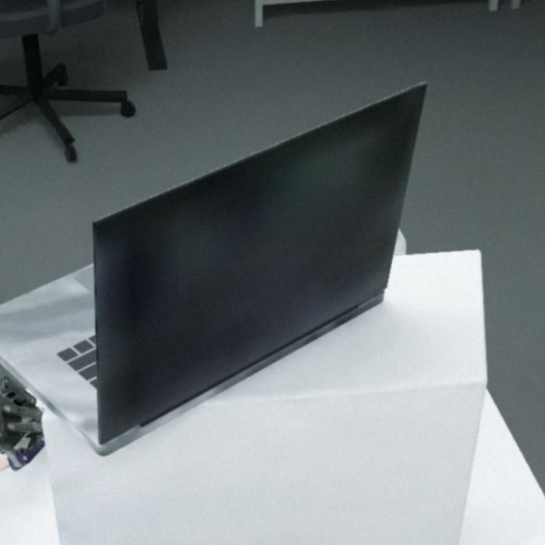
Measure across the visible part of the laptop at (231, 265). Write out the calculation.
Physical size ≈ 42.9 cm
Endpoints: (21, 382), (411, 165)
Size in the image = √((411 − 21)² + (382 − 165)²) = 446 px
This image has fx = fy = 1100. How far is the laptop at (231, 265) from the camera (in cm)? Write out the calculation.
Depth = focal length × physical size ÷ size in the image = 1100 × 42.9 ÷ 446 = 105.8 cm
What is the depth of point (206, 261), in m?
0.931
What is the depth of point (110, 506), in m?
1.110
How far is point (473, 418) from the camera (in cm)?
109.3
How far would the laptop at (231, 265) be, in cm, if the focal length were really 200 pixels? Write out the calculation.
Depth = focal length × physical size ÷ size in the image = 200 × 42.9 ÷ 446 = 19.2 cm
